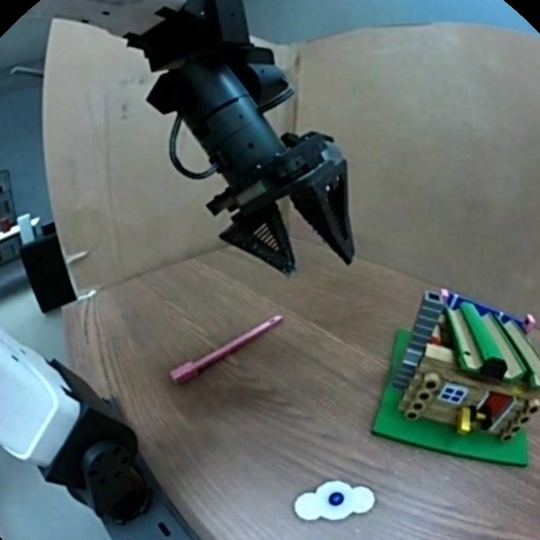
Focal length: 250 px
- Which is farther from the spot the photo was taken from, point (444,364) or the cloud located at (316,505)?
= point (444,364)
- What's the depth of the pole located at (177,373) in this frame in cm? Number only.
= 32.6
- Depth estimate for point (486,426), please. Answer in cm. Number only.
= 17.8
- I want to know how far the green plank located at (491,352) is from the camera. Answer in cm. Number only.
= 17.1
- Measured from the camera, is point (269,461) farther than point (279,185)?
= Yep.
